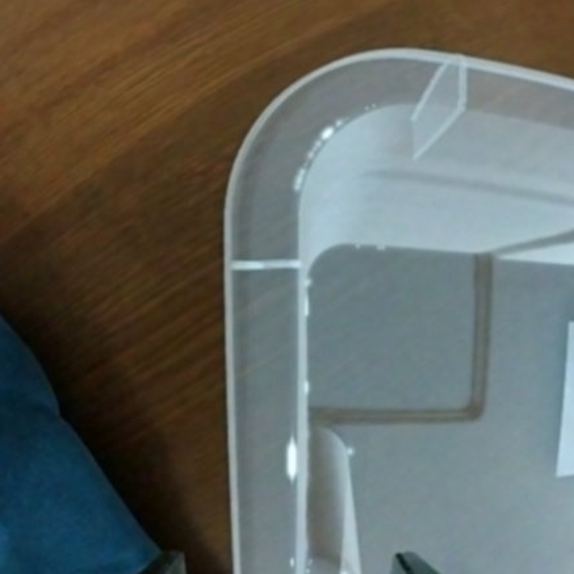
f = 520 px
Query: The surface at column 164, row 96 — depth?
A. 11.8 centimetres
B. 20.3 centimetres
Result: B
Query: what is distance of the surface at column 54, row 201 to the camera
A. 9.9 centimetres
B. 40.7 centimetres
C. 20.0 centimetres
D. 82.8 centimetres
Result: C
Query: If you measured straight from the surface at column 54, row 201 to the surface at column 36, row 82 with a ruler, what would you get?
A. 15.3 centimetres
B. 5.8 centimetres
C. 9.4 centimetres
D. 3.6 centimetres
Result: B
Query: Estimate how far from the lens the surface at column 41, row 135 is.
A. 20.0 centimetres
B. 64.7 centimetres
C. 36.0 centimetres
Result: A
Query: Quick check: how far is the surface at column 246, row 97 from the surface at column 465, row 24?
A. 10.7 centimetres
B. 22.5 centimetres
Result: A
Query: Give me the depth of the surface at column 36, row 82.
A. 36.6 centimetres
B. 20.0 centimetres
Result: B
